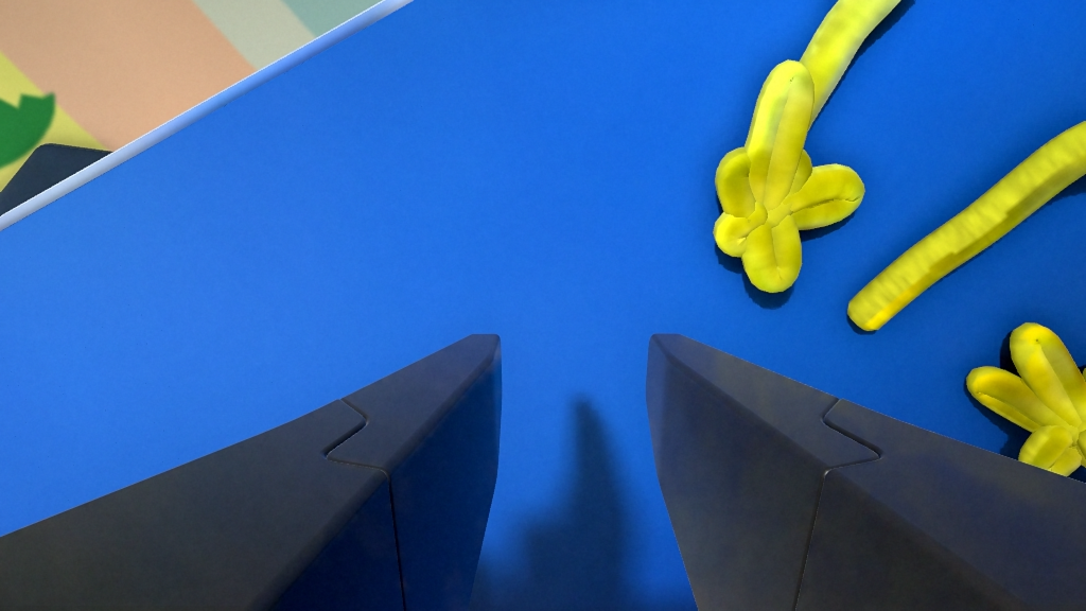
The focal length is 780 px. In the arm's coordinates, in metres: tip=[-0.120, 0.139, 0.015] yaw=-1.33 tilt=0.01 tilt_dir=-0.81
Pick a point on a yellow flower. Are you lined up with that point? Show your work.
Yellow flower: at (894, 280)
Going straight down, the gripper lands at: (562, 212)
Error right in the image: about 0.067 m
Error up in the image: about -0.012 m
Image right, in the arm's axes = (cos(yaw), sin(yaw)) = (cos(-1.33), sin(-1.33)) = (0.238, -0.971)
Image up, in the arm's axes = (-sin(yaw), cos(yaw)) = (0.971, 0.238)
Move = error right * image right + error up * image up = 0.067 * (0.238, -0.971) + (-0.012) * (0.971, 0.238) = (0.004, -0.068) m
Goal = tip + move = (-0.120, 0.139) + (0.004, -0.068) = (-0.116, 0.071) m
Length of the move = sqrt(0.004^2 + (-0.068)^2) = 0.068 m
Lined up (within 0.02 m)? 0.068 >= 0.02, so no
